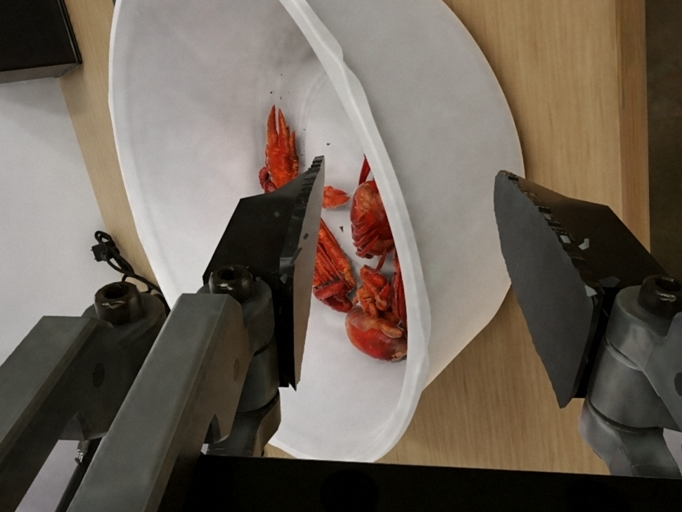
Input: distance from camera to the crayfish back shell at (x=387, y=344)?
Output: 28.7 cm
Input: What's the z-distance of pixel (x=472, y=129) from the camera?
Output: 19.0 cm
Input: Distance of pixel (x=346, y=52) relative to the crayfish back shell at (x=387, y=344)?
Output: 16.2 cm
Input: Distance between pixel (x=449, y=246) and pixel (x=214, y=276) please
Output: 12.2 cm
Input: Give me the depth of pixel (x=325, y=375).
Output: 30.9 cm
